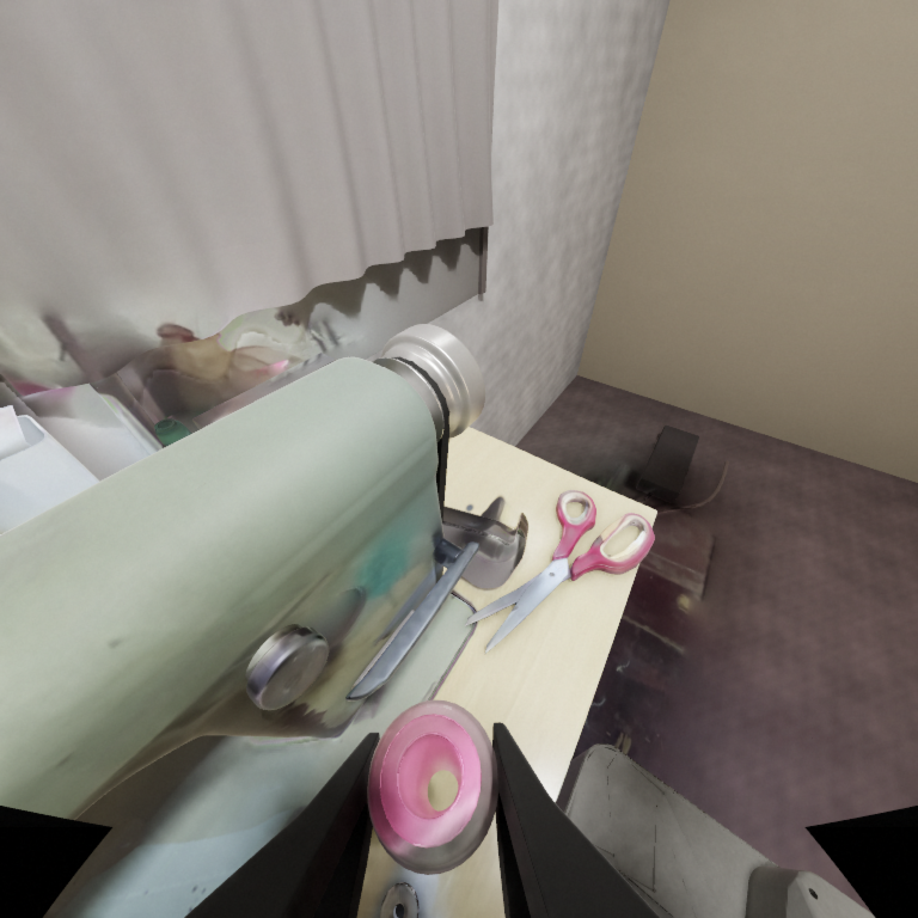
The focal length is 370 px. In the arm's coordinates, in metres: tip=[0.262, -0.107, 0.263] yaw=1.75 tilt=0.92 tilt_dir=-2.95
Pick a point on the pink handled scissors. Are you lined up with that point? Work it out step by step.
Pink handled scissors: at (536, 589)
Going straight down, the gripper lands at: (452, 795)
Gap right in the picture: about 0.075 m
Gap up in the picture: about 0.139 m
Picture right, in the arm's axes = (cos(yaw), sin(yaw)) = (cos(1.75), sin(1.75)) = (-0.178, 0.984)
Picture up, in the arm's axes = (-sin(yaw), cos(yaw)) = (-0.984, -0.178)
Move = gap right * picture right + gap up * picture up = 0.075 * (-0.178, 0.984) + 0.139 * (-0.984, -0.178) = (-0.150, 0.049) m
Target = tip + move = (0.262, -0.107) + (-0.150, 0.049) = (0.112, -0.058) m
Distance to move = sqrt((-0.150)^2 + 0.049^2) = 0.158 m
Lined up (within 0.02 m)? 0.158 >= 0.02, so no
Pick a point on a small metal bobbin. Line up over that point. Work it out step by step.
Small metal bobbin: at (395, 894)
Going straight down, the gripper lands at: (452, 795)
Gap right in the picture: about -0.032 m
Gap up in the picture: about -0.042 m
Picture right, in the arm's axes = (cos(yaw), sin(yaw)) = (cos(1.75), sin(1.75)) = (-0.178, 0.984)
Picture up, in the arm's axes = (-sin(yaw), cos(yaw)) = (-0.984, -0.178)
Move = gap right * picture right + gap up * picture up = -0.032 * (-0.178, 0.984) + (-0.042) * (-0.984, -0.178) = (0.047, -0.024) m
Target = tip + move = (0.262, -0.107) + (0.047, -0.024) = (0.309, -0.131) m
Distance to move = sqrt(0.047^2 + (-0.024)^2) = 0.053 m
Lined up before the move (within 0.02 m)? 0.053 >= 0.02, so no
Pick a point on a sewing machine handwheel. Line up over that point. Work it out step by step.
Sewing machine handwheel: at (469, 395)
Going straight down, the gripper lands at: (452, 795)
Gap right in the picture: about 0.012 m
Gap up in the picture: about 0.186 m
Picture right, in the arm's axes = (cos(yaw), sin(yaw)) = (cos(1.75), sin(1.75)) = (-0.178, 0.984)
Picture up, in the arm's axes = (-sin(yaw), cos(yaw)) = (-0.984, -0.178)
Move = gap right * picture right + gap up * picture up = 0.012 * (-0.178, 0.984) + 0.186 * (-0.984, -0.178) = (-0.185, -0.021) m
Target = tip + move = (0.262, -0.107) + (-0.185, -0.021) = (0.077, -0.128) m
Distance to move = sqrt((-0.185)^2 + (-0.021)^2) = 0.186 m
Lined up before the move (within 0.02 m)? 0.186 >= 0.02, so no
